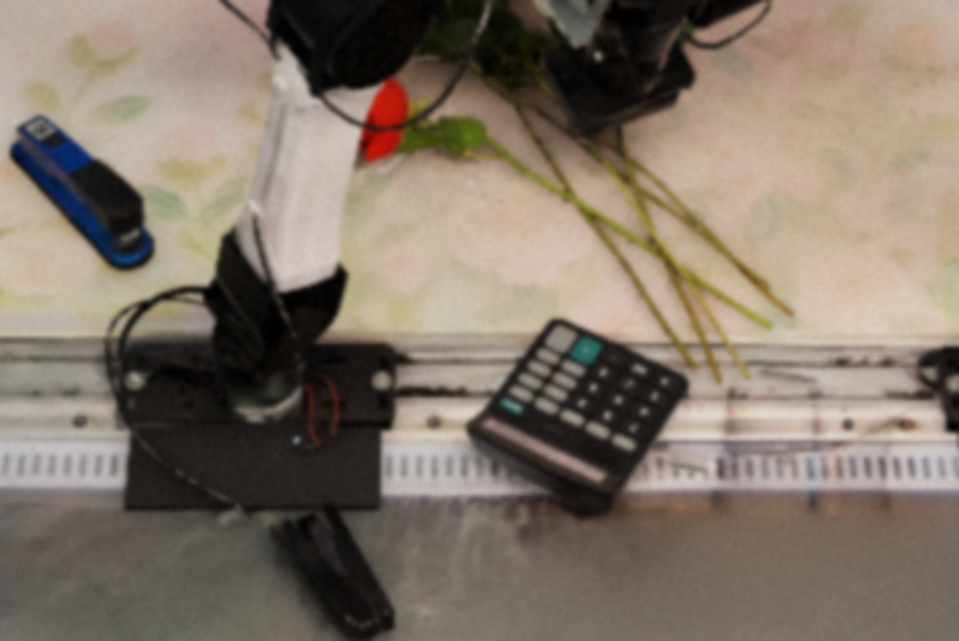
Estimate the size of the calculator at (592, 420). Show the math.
Actual size ≈ 12.1 cm
Endpoints: (513, 369), (645, 455)
Size in the image = √((645 − 513)² + (455 − 369)²) = 158 px
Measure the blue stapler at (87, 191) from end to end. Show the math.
Actual size ≈ 15.3 cm
Endpoints: (20, 124), (152, 256)
Size in the image = √((152 − 20)² + (256 − 124)²) = 187 px
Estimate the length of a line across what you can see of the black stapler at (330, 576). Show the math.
Actual size ≈ 4.6 cm
Endpoints: (305, 591), (364, 557)
Size in the image = √((364 − 305)² + (591 − 557)²) = 68 px
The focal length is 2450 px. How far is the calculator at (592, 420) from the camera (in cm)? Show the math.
Depth = focal length × actual size / size in the image = 2450 × 12.1 / 158 = 187.6 cm
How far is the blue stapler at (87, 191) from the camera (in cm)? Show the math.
Depth = focal length × actual size / size in the image = 2450 × 15.3 / 187 = 200.5 cm
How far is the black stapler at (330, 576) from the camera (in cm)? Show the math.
Depth = focal length × actual size / size in the image = 2450 × 4.6 / 68 = 165.7 cm
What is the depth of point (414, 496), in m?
1.773
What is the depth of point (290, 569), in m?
1.728
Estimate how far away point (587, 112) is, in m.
1.817
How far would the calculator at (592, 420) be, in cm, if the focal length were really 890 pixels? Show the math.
Depth = focal length × actual size / size in the image = 890 × 12.1 / 158 = 68.2 cm
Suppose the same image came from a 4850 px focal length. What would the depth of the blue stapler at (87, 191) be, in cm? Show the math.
Depth = focal length × actual size / size in the image = 4850 × 15.3 / 187 = 396.8 cm
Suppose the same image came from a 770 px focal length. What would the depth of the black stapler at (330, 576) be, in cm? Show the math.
Depth = focal length × actual size / size in the image = 770 × 4.6 / 68 = 52.1 cm
